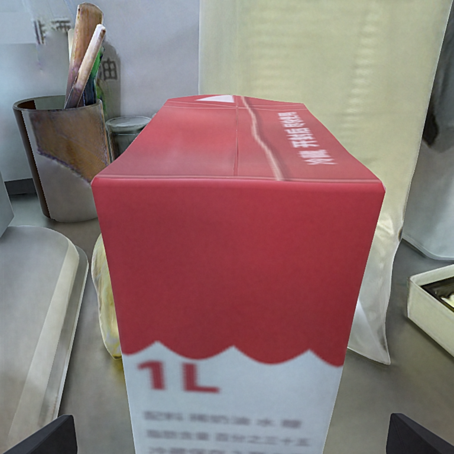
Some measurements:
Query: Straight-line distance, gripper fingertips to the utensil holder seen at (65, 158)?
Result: 39.3 cm
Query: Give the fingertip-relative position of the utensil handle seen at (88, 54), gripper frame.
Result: 15.0 cm left, 16.2 cm up, 32.3 cm forward
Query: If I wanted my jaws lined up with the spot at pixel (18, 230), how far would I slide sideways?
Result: 20.5 cm left
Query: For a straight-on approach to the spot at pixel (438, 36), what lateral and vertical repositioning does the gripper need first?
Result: 16.6 cm right, 15.7 cm up
